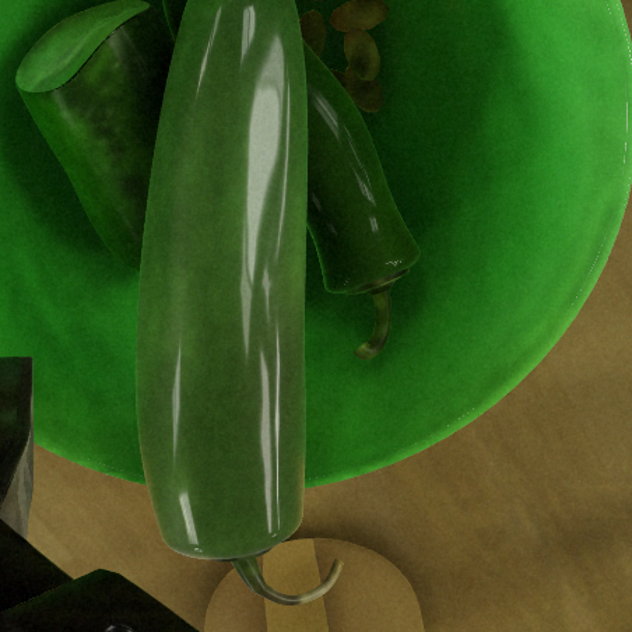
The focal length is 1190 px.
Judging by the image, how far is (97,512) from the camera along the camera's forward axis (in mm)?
368

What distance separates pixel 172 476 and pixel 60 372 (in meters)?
0.05

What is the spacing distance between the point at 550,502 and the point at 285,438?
0.16m

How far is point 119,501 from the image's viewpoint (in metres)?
0.37

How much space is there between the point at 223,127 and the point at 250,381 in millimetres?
51

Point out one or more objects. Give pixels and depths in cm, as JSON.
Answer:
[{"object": "dark green vegetable", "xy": [357, 252], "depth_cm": 27.9}, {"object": "seeds", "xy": [354, 77], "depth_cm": 29.9}, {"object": "long light green vegetable", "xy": [196, 457], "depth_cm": 24.2}]

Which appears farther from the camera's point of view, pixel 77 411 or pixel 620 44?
pixel 77 411

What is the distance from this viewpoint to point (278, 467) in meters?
0.25

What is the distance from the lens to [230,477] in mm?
243

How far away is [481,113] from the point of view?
0.28m

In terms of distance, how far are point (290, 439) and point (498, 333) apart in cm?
5.8

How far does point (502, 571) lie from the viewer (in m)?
0.40

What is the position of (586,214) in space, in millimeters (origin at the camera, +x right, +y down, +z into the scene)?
(56, -21, 260)

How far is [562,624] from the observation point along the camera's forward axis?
1.355ft

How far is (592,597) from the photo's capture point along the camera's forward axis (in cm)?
40.8

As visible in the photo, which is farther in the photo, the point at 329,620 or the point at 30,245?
the point at 329,620

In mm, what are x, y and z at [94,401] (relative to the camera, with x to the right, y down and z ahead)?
(-53, 21, 281)

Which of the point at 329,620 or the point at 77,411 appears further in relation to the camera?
the point at 329,620
